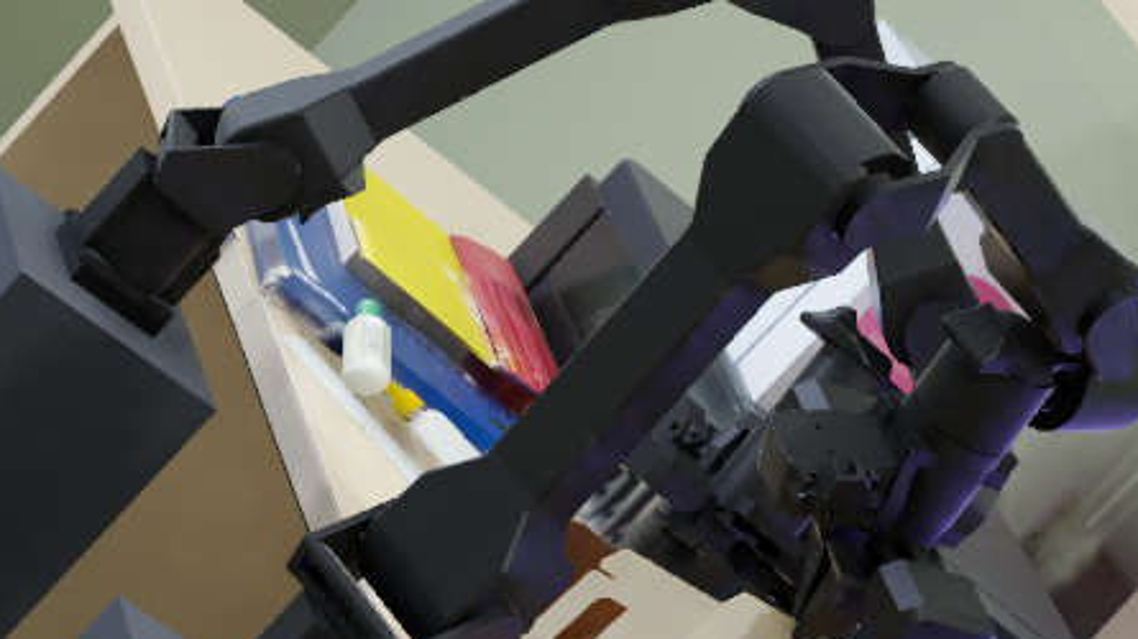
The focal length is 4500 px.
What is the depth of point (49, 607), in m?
3.480
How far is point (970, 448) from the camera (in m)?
2.238
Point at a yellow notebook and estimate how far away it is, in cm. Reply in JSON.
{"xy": [374, 215], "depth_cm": 288.6}
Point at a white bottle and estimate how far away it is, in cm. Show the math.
Position in the image: (369, 336)
Endpoints: (366, 315), (366, 396)
Size in the image = 396 - 315 = 81 px
Actual size ≈ 5.0 cm
Depth = focal length · actual size / size in the image = 4500 · 5.0 / 81 = 277.8 cm
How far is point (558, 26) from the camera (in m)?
2.429
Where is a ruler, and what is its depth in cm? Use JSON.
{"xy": [308, 361], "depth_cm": 266.6}
